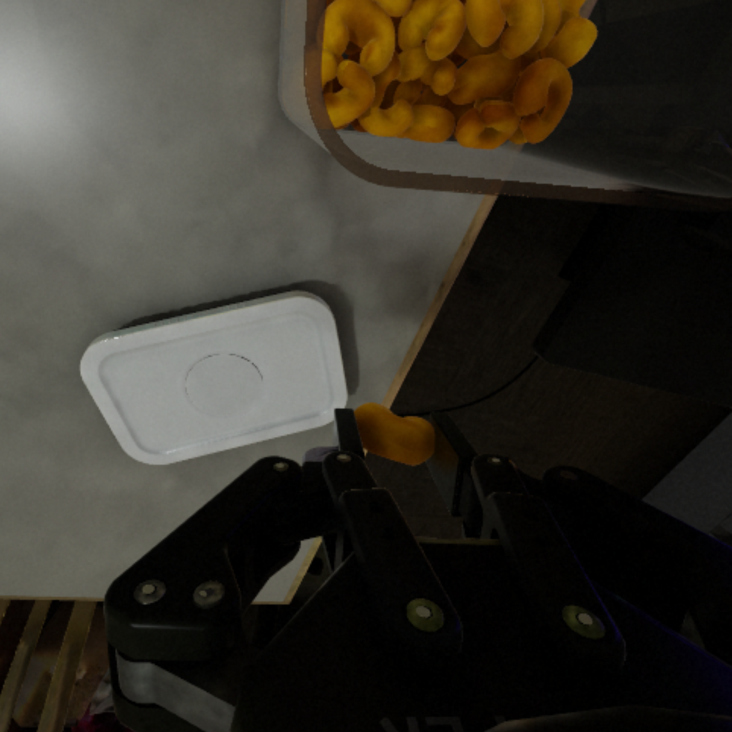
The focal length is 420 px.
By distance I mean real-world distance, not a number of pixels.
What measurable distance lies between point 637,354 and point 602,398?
1.311 metres

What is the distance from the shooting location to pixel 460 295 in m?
1.222

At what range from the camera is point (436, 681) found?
0.067 metres

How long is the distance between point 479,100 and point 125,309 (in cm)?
23.8

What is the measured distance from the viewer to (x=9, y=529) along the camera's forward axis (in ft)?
1.061

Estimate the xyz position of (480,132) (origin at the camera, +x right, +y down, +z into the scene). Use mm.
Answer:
(58, -124, 227)

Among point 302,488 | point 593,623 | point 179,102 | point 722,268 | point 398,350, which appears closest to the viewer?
point 593,623

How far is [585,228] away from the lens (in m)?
1.215

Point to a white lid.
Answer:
[163, 416]

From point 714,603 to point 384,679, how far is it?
6.6cm

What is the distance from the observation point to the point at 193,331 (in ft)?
0.799

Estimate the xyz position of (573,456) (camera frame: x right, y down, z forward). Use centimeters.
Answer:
(77.8, 34.2, 176.0)

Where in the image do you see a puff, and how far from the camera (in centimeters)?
(372, 424), 15.9 centimeters

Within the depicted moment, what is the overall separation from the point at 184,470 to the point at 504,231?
1.055 meters

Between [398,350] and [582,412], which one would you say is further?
[582,412]

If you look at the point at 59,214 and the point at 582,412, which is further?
the point at 582,412

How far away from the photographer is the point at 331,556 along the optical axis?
117 millimetres

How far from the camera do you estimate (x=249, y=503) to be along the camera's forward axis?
99mm

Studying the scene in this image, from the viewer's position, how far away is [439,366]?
4.401ft
